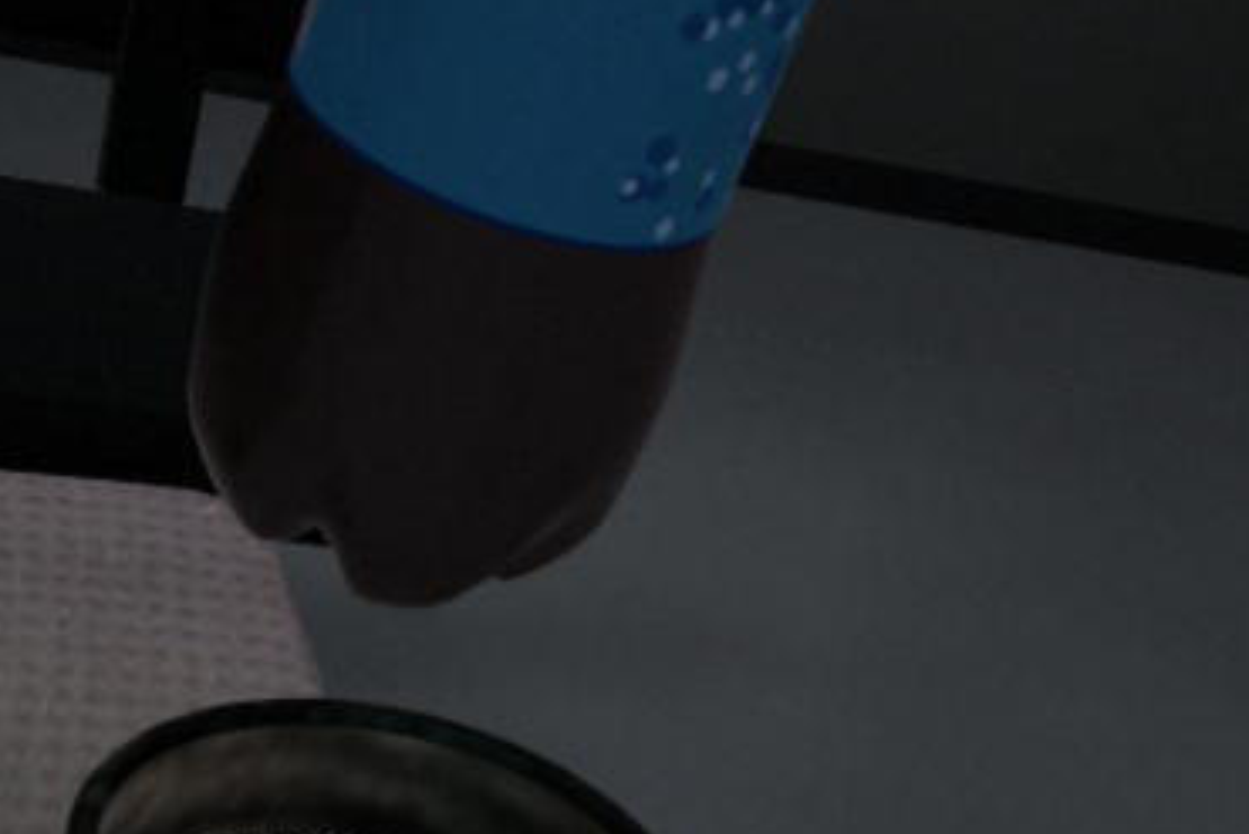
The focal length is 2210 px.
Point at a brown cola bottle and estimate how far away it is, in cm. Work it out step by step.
Position in the image: (551, 271)
Endpoints: (270, 108), (702, 273)
Size in the image = √((702 - 270)² + (273 - 108)²) = 462 px
Actual size ≈ 5.1 cm
Distance = focal length · actual size / size in the image = 2210 · 5.1 / 462 = 24.4 cm
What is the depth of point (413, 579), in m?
0.25
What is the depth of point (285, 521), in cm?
25.9
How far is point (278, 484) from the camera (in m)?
0.25
